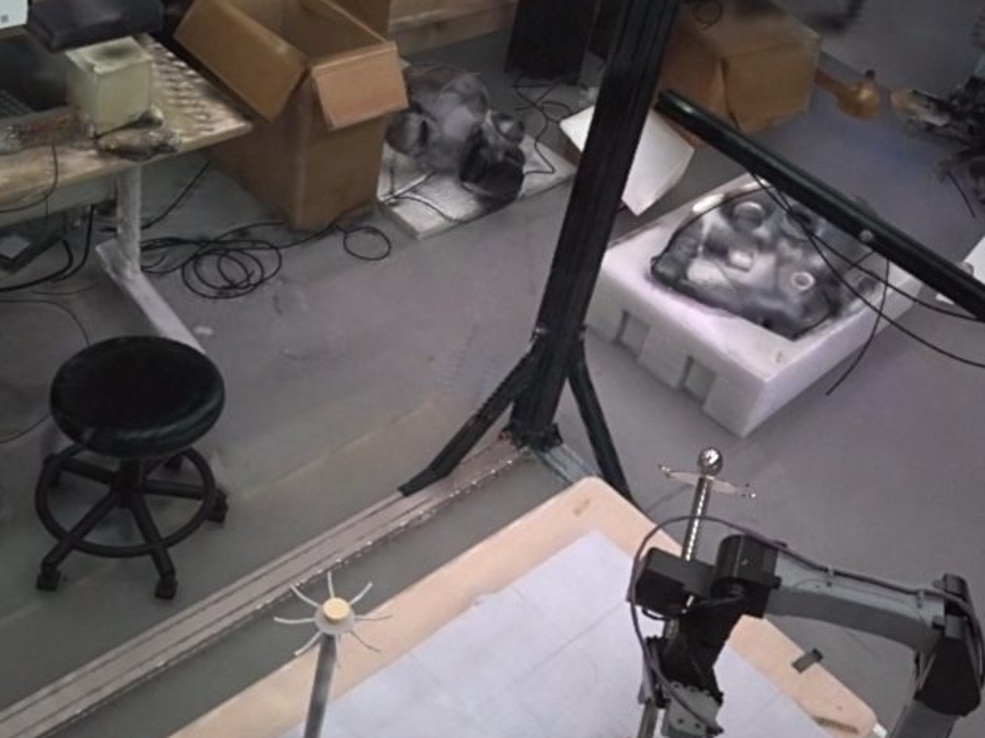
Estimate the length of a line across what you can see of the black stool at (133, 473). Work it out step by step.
Actual size ≈ 44.2 cm
Endpoints: (127, 558), (143, 335)
Size in pixels = √((143 − 127)² + (558 − 335)²) = 224 px
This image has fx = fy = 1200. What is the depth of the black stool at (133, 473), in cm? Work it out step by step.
Distance = focal length × actual size / size in pixels = 1200 × 44.2 / 224 = 236.8 cm
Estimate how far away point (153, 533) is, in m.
2.40
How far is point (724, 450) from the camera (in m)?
3.08
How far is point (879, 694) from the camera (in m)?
2.61
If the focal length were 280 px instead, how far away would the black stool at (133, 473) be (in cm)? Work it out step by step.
Distance = focal length × actual size / size in pixels = 280 × 44.2 / 224 = 55.2 cm
